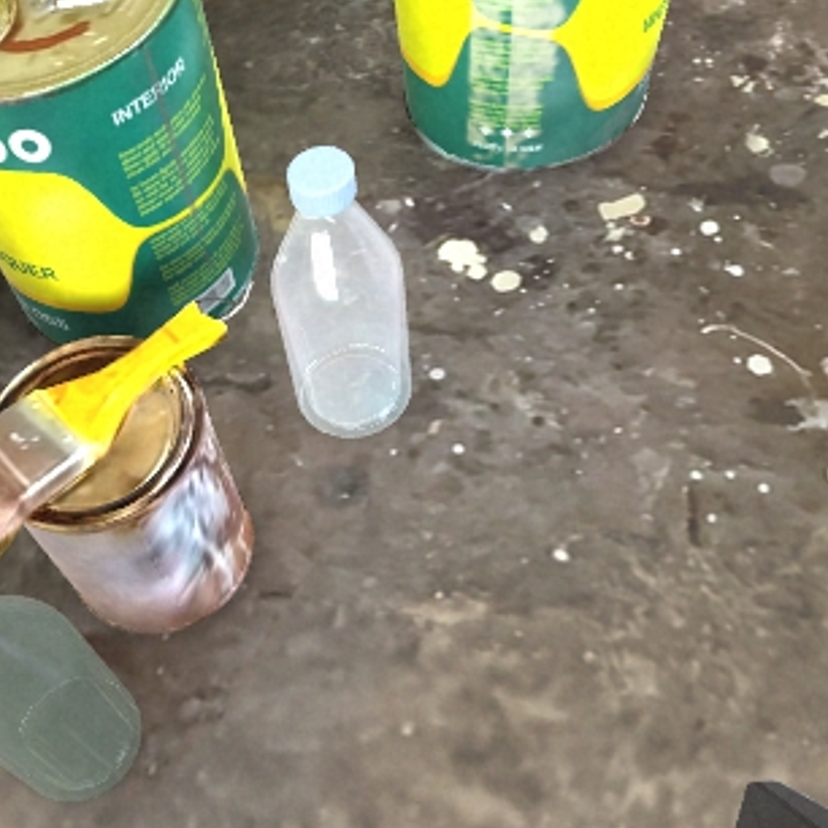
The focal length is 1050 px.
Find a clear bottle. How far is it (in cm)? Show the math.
Location: (336, 263)
Edges: (281, 333), (405, 309)
Size in the image = sqrt((405 - 281)^2 + (333 - 309)^2) = 126 px
Real size: about 6.6 cm
Depth = focal length * real size / size in the image = 1050 * 6.6 / 126 = 55.0 cm
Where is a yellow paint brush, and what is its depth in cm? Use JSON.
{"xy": [82, 428], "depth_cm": 47.4}
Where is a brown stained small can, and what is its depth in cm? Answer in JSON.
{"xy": [185, 556], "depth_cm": 51.6}
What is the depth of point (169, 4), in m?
0.517
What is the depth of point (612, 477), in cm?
57.9
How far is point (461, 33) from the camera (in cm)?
62.8
